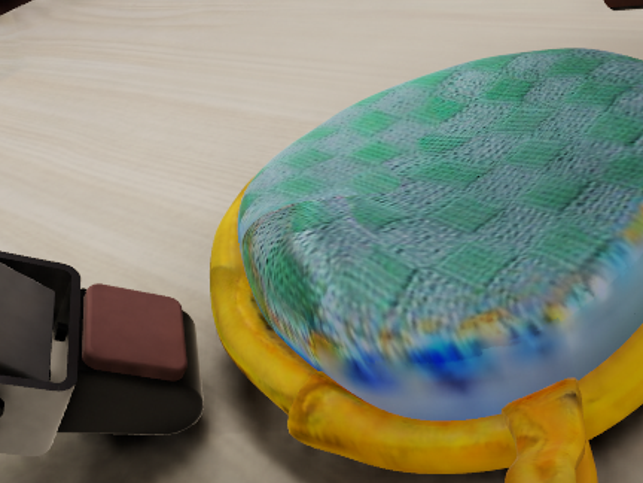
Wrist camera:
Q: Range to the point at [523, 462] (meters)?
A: 0.122 m.
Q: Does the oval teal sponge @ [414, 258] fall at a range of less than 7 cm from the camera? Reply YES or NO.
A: NO.
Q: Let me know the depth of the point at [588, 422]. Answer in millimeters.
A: 134 mm.
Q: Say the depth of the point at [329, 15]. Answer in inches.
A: 14.6 in.
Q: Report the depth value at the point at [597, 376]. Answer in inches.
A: 5.4 in.
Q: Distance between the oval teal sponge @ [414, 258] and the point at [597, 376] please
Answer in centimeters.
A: 3.7 cm.
